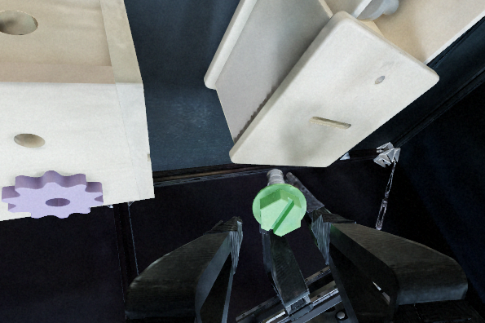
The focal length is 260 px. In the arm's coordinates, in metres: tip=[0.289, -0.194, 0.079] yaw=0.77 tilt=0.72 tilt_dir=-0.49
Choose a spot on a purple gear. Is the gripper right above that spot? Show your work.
Purple gear: at (28, 191)
Where the gripper would land: (274, 211)
Gap right in the image: about -0.135 m
Gap up in the image: about 0.006 m
Image right, in the arm's axes = (cos(yaw), sin(yaw)) = (cos(0.77), sin(0.77)) = (0.718, 0.696)
Image up, in the arm's axes = (-sin(yaw), cos(yaw)) = (-0.696, 0.718)
Move = gap right * image right + gap up * image up = -0.135 * (0.718, 0.696) + 0.006 * (-0.696, 0.718) = (-0.101, -0.090) m
Target = tip + move = (0.289, -0.194) + (-0.101, -0.090) = (0.188, -0.284) m
Distance to move = sqrt((-0.101)^2 + (-0.090)^2) = 0.135 m
Lined up (within 0.02 m)? 0.135 >= 0.02, so no
